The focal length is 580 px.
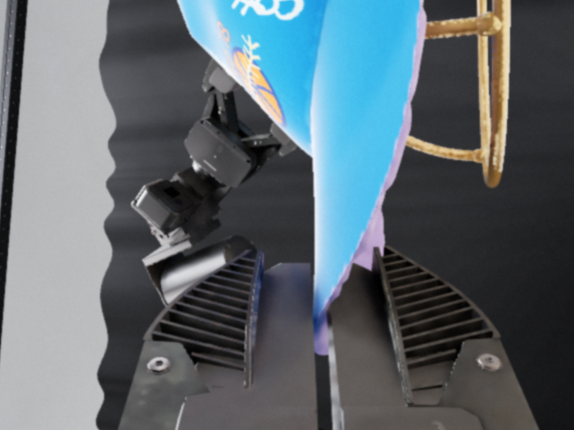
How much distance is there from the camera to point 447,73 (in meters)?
1.751

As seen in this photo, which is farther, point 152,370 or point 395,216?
point 395,216

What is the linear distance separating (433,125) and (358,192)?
1702mm

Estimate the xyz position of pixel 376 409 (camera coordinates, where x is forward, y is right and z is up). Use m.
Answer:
(0.115, 0.018, -0.038)

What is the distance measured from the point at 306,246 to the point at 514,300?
2.126 ft

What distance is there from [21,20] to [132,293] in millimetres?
934

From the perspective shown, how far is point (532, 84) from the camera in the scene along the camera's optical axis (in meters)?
1.688

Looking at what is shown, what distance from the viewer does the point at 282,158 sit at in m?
1.946

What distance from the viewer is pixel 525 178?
166.7 cm

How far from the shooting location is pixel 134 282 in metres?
2.049

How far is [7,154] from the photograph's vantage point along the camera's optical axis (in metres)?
1.669

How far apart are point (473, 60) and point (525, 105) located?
20.1 cm

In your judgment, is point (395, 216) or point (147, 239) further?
point (147, 239)

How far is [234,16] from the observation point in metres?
0.195

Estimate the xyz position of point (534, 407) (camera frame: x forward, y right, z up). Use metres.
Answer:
(1.600, 0.684, -0.533)

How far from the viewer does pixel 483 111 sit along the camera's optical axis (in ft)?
0.922
